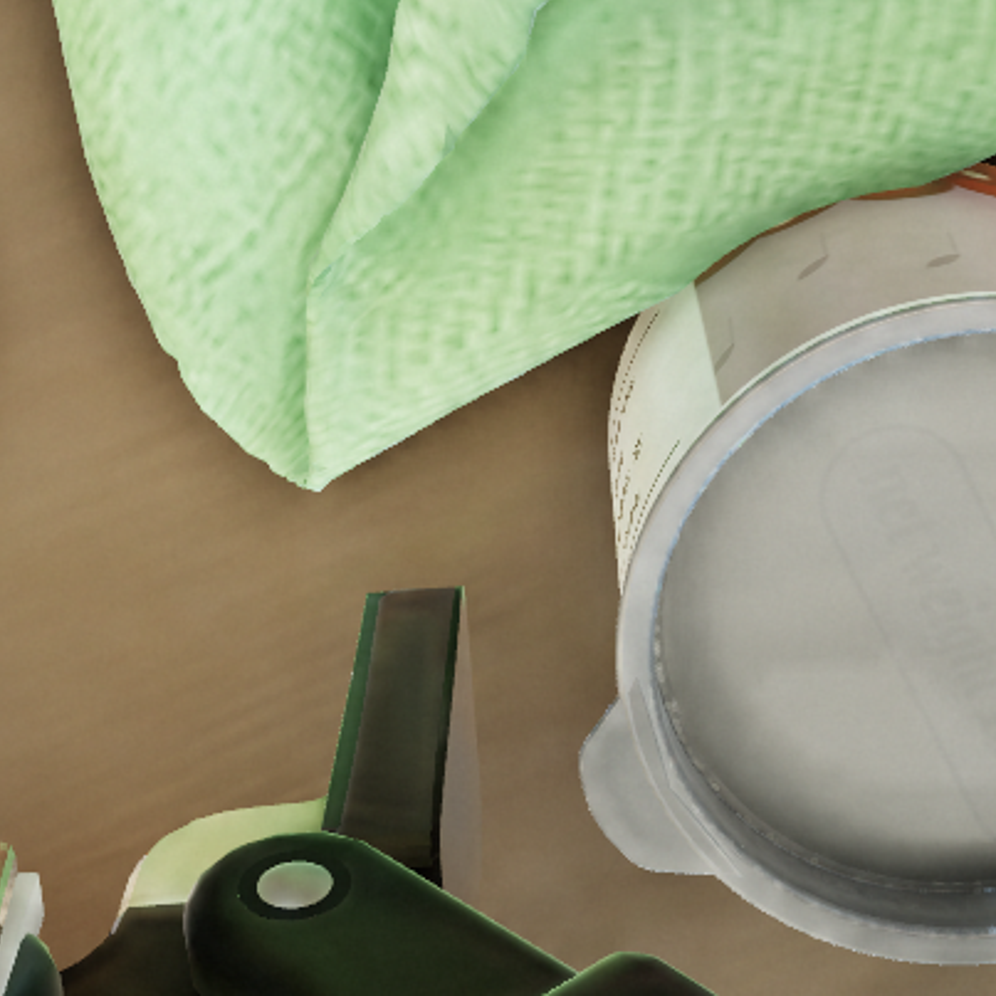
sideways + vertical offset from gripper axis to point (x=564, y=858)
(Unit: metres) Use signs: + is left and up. [+0.036, -0.065]
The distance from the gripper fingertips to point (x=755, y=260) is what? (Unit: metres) 0.047
